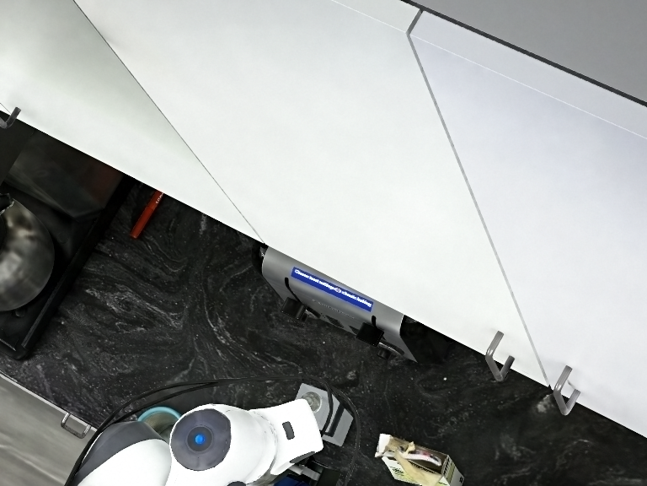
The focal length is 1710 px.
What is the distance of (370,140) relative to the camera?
4.574ft

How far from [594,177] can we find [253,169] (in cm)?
63.1

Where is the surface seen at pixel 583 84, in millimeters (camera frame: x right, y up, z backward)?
(162, 98, -1065)

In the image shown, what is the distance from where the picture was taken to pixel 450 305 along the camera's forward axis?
6.048ft

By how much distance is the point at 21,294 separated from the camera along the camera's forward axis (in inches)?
102.78

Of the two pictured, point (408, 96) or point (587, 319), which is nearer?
point (408, 96)

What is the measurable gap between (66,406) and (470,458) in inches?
24.58

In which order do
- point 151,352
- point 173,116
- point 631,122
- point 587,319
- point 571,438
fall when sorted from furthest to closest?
point 151,352 → point 571,438 → point 173,116 → point 587,319 → point 631,122

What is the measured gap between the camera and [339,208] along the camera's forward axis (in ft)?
5.564

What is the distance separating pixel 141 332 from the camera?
8.562ft

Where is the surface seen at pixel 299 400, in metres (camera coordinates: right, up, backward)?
(-0.028, -0.184, -2.003)

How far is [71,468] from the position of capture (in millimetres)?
3492

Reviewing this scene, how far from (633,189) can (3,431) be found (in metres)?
2.592

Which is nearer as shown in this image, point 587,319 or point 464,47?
point 464,47

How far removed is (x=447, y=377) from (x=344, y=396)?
490 mm

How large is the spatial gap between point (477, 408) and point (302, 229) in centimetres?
65.8

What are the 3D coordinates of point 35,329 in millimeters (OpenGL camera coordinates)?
(-440, -132, -2620)

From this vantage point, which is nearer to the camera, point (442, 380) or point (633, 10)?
point (633, 10)

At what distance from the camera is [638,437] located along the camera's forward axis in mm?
2394

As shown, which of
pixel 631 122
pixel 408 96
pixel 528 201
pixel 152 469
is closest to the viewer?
pixel 631 122

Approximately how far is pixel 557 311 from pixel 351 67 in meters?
0.456

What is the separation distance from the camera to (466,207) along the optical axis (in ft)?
4.686

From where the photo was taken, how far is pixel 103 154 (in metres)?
2.149
